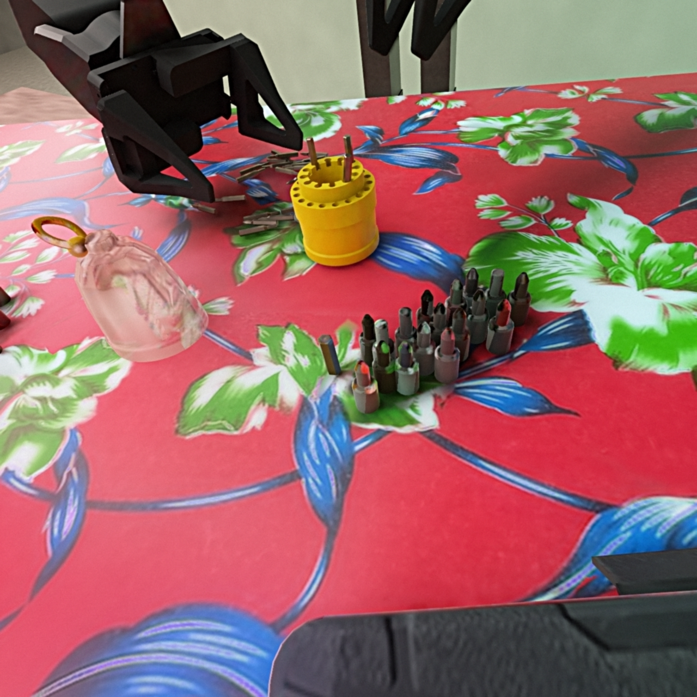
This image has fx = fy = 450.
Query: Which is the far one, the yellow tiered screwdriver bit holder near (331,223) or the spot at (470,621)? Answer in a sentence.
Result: The yellow tiered screwdriver bit holder near (331,223) is deeper.
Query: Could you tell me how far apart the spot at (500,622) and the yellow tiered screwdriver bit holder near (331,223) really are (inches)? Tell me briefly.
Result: approx 8.1in
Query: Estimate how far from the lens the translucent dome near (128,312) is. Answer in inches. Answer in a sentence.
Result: That's 8.9in.
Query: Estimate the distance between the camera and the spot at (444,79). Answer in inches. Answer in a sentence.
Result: The spot at (444,79) sits about 27.7in away.
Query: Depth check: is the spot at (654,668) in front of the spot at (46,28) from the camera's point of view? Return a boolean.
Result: true
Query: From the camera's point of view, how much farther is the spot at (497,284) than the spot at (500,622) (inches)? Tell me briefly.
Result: Just about 4.3in.
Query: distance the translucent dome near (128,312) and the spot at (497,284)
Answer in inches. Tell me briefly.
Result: ~7.2in
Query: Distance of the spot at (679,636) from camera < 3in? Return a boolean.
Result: false
